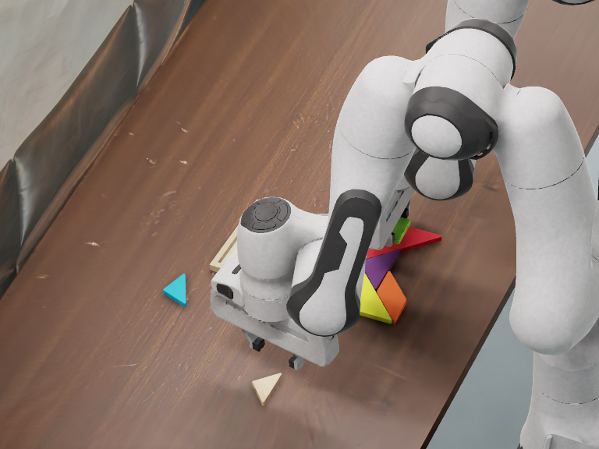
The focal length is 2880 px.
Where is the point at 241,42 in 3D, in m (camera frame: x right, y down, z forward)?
(-0.096, -0.300, 4.751)

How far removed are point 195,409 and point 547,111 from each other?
80.4cm

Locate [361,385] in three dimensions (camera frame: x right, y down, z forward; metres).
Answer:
(0.090, 0.234, 4.192)

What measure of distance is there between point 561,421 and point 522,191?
0.416m

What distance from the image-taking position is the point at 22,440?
4143 millimetres

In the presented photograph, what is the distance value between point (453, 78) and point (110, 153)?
1053mm

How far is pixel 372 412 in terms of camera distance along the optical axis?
415.3cm

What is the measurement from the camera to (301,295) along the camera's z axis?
389.4cm

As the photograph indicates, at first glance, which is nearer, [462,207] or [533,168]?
[533,168]

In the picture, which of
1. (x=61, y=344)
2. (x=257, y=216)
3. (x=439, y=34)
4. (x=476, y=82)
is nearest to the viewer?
(x=476, y=82)

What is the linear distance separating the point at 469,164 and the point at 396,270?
0.321 metres

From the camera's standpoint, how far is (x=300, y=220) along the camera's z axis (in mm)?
3946

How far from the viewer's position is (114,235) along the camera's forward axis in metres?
4.436

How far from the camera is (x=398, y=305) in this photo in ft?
14.086

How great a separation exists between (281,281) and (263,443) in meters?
0.267

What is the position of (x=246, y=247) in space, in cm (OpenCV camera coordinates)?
(-7.2, 3.2, 395.3)

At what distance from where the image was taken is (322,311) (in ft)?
12.765

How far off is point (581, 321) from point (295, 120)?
96.4 centimetres

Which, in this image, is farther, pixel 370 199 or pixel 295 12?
pixel 295 12

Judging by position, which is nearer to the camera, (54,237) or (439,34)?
(54,237)

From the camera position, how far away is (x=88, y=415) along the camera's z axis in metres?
4.172

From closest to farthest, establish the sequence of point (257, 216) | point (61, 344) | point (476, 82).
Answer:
point (476, 82), point (257, 216), point (61, 344)

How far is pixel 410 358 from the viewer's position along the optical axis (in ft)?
13.868
